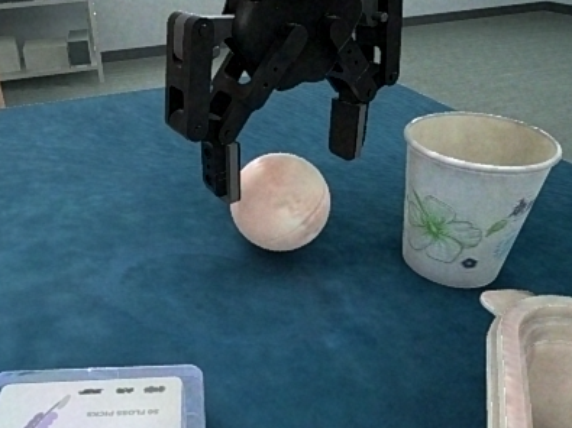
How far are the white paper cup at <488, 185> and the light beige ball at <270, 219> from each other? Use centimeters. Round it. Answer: 11
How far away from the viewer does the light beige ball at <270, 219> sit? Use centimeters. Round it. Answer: 29
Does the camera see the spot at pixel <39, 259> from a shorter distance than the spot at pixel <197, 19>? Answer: nope
